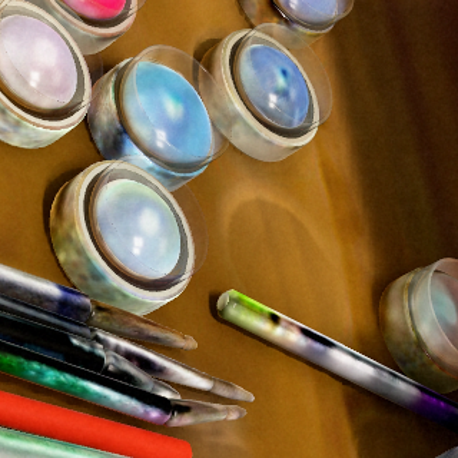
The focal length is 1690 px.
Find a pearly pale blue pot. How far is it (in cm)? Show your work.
Pixel: (148, 209)
Endpoints: (107, 166), (183, 280)
Apparent span = sqrt((183 - 107)**2 + (280 - 166)**2) = 137 px
Real span ~ 3.4 cm
Depth = focal length * real span / apparent span = 1690 * 3.4 / 137 = 41.9 cm
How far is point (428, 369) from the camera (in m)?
0.49
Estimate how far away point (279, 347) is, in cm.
46.2
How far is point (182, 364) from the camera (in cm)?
42.4
